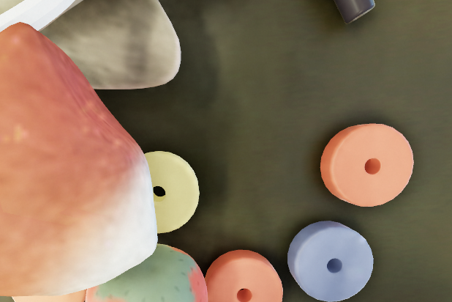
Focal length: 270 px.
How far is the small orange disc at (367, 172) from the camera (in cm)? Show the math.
True size ≈ 3.7 cm
Opposite edges: (367, 123), (367, 206)
Size in pixels = 206 − 123 = 83 px
Distance from the camera = focal length × true size / size in pixels = 270 × 3.7 / 83 = 12.0 cm
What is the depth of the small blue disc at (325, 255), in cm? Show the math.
True size ≈ 3.8 cm
Opposite edges: (300, 230), (359, 290)
Size in pixels = √((359 − 300)² + (290 − 230)²) = 84 px
Distance from the camera = focal length × true size / size in pixels = 270 × 3.8 / 84 = 12.2 cm
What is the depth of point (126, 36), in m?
0.10
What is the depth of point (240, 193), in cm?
13.0
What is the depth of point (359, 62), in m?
0.12
